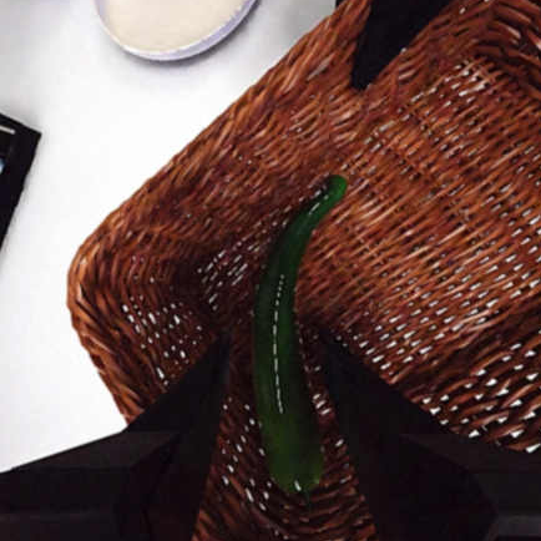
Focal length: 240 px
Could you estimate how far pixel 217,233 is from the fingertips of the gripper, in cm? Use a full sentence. Pixel 217,233 sits 6.7cm from the gripper's fingertips.
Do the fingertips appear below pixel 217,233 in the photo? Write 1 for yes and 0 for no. 1.
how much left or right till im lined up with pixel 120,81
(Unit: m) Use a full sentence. Relative to the jaws, the side-to-side position of pixel 120,81 is 0.167m to the left.
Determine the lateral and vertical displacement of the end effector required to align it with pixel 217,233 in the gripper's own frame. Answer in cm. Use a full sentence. Aligning the claw with pixel 217,233 in the gripper frame takes 3.3cm to the left and 4.1cm up.
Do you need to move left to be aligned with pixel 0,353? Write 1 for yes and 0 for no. 1
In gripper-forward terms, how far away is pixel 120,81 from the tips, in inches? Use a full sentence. Ignoring sideways offset, pixel 120,81 is ahead of the fingertips along the tool axis by 8.6in.
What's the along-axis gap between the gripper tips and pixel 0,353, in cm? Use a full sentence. Looking down the gripper's axis, the fingertips are behind pixel 0,353 by 12.9cm.
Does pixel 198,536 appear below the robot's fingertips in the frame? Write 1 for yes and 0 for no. 1.
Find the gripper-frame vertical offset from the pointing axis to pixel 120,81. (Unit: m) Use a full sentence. The up/down offset of pixel 120,81 from the tool axis, in the gripper frame, is 0.170m up.
